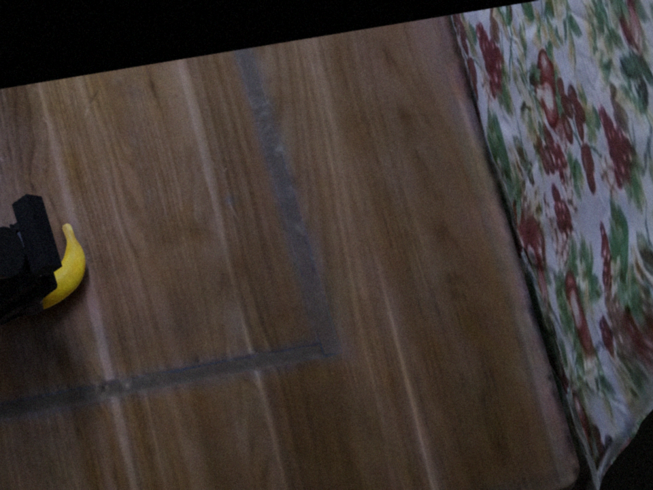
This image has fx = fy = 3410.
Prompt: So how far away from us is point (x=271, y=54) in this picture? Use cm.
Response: 422cm

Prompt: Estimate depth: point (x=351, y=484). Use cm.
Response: 399cm

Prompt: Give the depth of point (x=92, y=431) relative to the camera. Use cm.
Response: 398cm

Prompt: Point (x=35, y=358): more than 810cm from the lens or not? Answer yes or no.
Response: no

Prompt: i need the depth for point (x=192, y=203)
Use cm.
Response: 412cm

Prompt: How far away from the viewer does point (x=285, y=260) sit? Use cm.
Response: 410cm

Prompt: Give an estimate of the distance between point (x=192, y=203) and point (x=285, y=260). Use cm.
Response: 13cm

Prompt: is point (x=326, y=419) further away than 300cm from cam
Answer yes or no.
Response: yes

